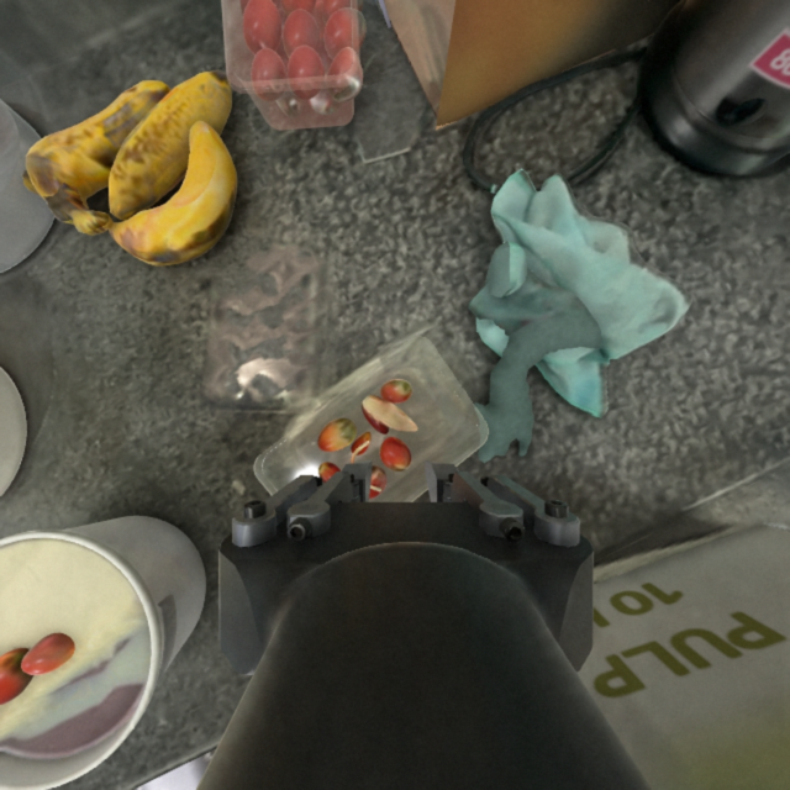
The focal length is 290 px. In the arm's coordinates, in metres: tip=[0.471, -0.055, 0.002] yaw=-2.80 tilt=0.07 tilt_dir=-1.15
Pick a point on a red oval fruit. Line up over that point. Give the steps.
Red oval fruit: at (396, 457)
Spot straight below the gripper: (398, 462)
Offset right in the image ≈ -0.001 m
Offset up in the image ≈ 0.003 m
Image right, in the arm's axes = (cos(yaw), sin(yaw)) = (cos(-2.80), sin(-2.80)) = (-0.942, -0.335)
Image up, in the arm's axes = (-sin(yaw), cos(yaw)) = (0.335, -0.942)
Move = offset right * image right + offset up * image up = -0.001 * (-0.942, -0.335) + 0.003 * (0.335, -0.942) = (0.002, -0.002) m
New position = tip + move = (0.471, -0.055) + (0.002, -0.002) = (0.473, -0.057) m
Distance to move = sqrt(0.002^2 + (-0.002)^2) = 0.003 m
Lined up before moving (within 0.02 m)? 0.003 < 0.02, so yes
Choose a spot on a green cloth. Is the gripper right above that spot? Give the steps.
Green cloth: at (556, 296)
Spot straight below the gripper: (398, 462)
Offset right in the image ≈ 0.115 m
Offset up in the image ≈ 0.119 m
Image right, in the arm's axes = (cos(yaw), sin(yaw)) = (cos(-2.80), sin(-2.80)) = (-0.942, -0.335)
Image up, in the arm's axes = (-sin(yaw), cos(yaw)) = (0.335, -0.942)
Move = offset right * image right + offset up * image up = 0.115 * (-0.942, -0.335) + 0.119 * (0.335, -0.942) = (-0.068, -0.151) m
New position = tip + move = (0.471, -0.055) + (-0.068, -0.151) = (0.403, -0.206) m
Distance to move = sqrt((-0.068)^2 + (-0.151)^2) = 0.166 m
Lined up (within 0.02 m)? 0.166 >= 0.02, so no
